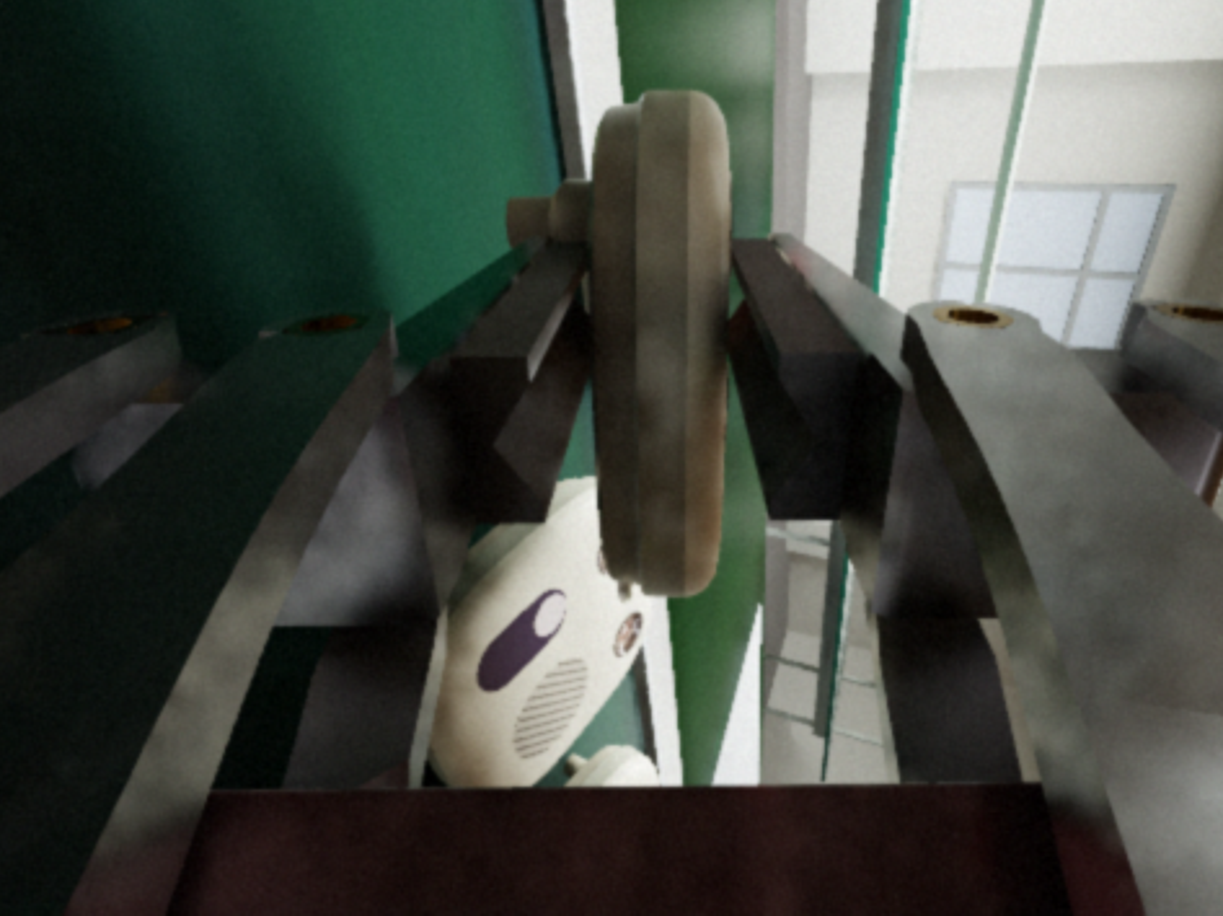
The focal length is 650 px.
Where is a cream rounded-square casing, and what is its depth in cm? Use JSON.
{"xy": [676, 360], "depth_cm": 10.5}
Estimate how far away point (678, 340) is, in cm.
10.4
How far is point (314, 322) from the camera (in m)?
0.053
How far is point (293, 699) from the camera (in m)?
0.165
